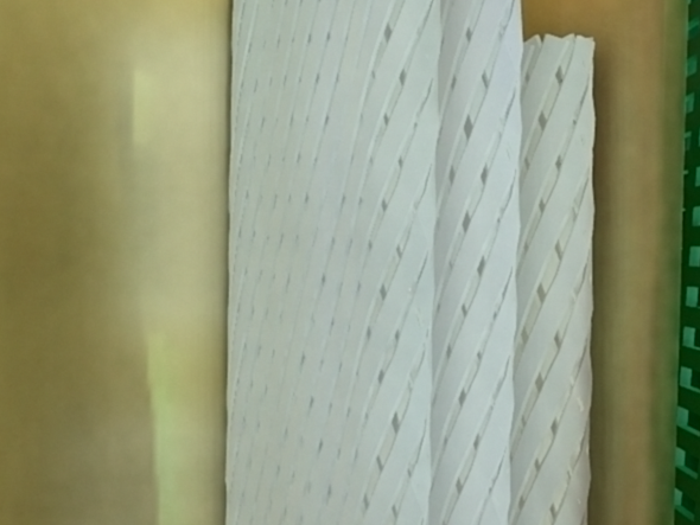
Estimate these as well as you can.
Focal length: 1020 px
Where along the depth axis is point column 407, row 298, counting from the camera? Answer: 150 mm
How much is the distance from point column 26, row 522 to point column 304, row 122? Answer: 93 mm
Tell me how far it is between point column 103, row 303 and point column 5, row 327. Answer: 18 mm
What is the distance between the camera and point column 685, row 318? Answer: 193 mm
How far back from the lens is point column 166, row 6? Answer: 197 mm
Is point column 26, row 522 nearer than 500 mm to the camera or not? Answer: yes
From this vantage point, how far off is point column 5, row 327? Answer: 192 mm
Estimate how far from the lens point column 103, row 303 is. Answer: 195 mm
